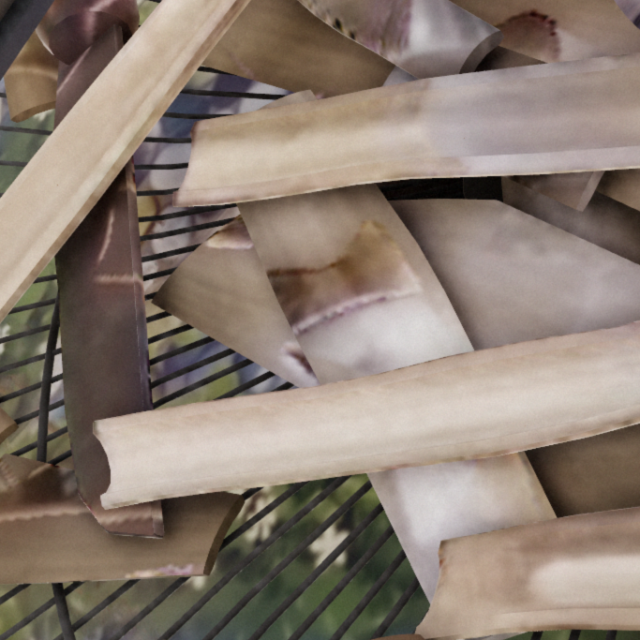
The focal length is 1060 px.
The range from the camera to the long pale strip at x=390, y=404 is 19 centimeters.
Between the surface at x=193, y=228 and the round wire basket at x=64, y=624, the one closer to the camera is the round wire basket at x=64, y=624.
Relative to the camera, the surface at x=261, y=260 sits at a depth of 25 centimeters.
